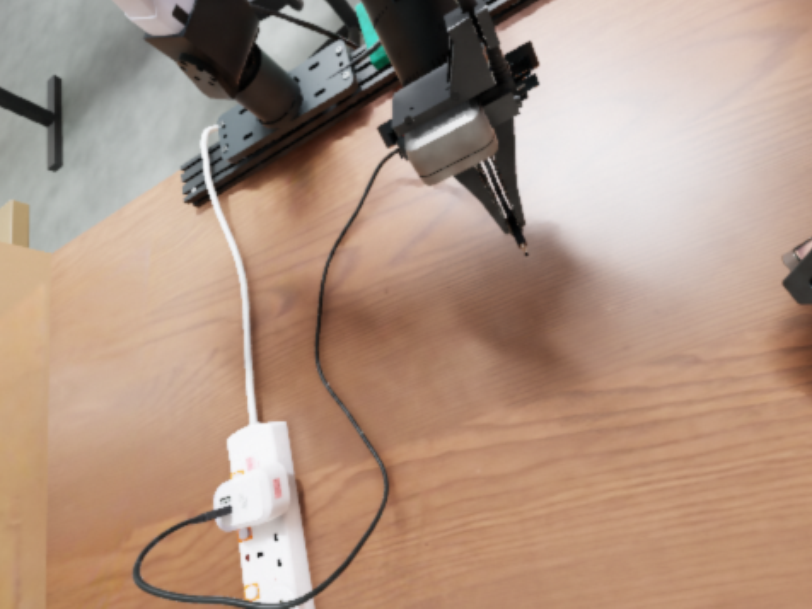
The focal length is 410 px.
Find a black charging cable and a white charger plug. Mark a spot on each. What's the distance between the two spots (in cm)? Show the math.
Black charging cable: at (159, 594), depth ≈ 27.8 cm
White charger plug: at (261, 485), depth ≈ 38.3 cm
Gap in the image plane ≈ 3.2 cm
Depth gap = 38.3 − 27.8 = 10.5 cm
Total distance = √(gap in the image plane² + depth gap²) = √(3.2² + 10.5²) = 11.0 cm
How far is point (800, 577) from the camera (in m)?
0.276
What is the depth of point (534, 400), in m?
0.361
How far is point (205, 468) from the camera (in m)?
0.485
